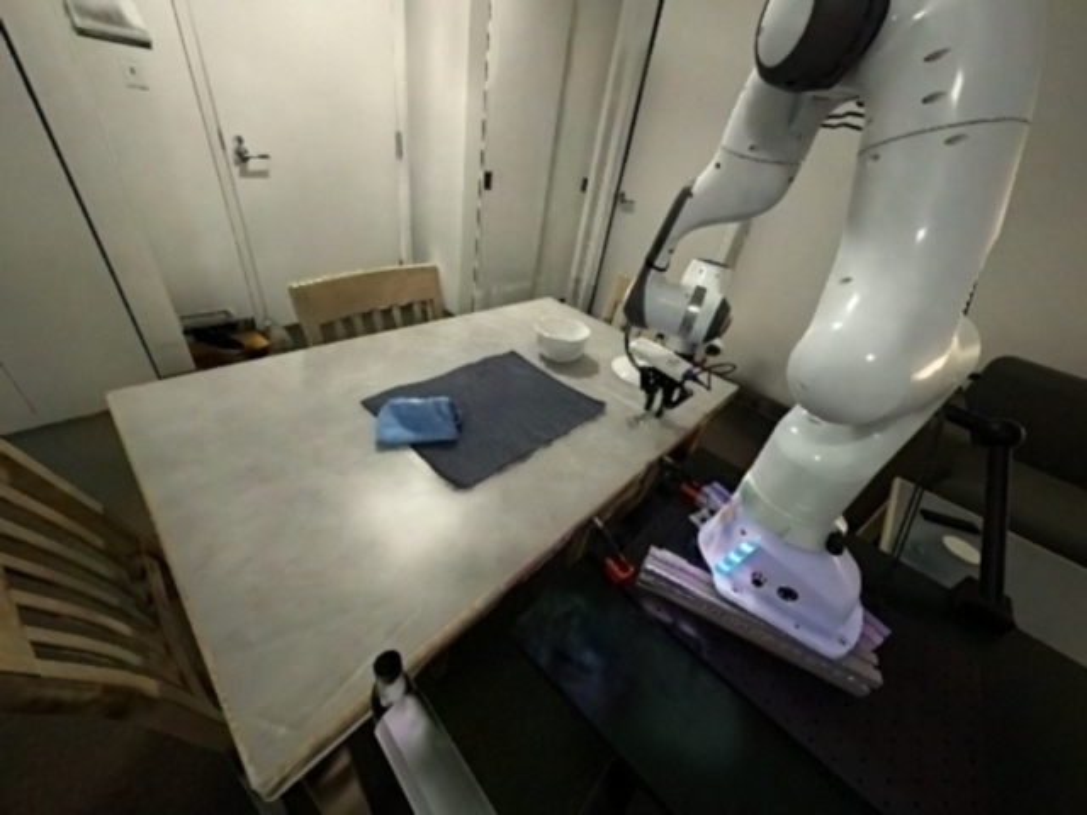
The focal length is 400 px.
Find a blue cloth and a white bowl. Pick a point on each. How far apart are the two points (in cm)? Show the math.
Blue cloth: pixel (394, 420), depth ≈ 74.3 cm
White bowl: pixel (554, 340), depth ≈ 102.9 cm
Gap across the image ≈ 36.4 cm
Depth gap = 102.9 - 74.3 = 28.6 cm
Distance = √(gap across the image² + depth gap²) = √(36.4² + 28.6²) = 46.3 cm
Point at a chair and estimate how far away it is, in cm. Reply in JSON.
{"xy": [338, 301], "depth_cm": 102.1}
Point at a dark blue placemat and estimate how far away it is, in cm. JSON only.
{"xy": [525, 415], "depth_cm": 86.4}
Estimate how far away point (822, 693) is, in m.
0.50
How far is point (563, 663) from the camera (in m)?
0.50
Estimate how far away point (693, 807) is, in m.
0.41
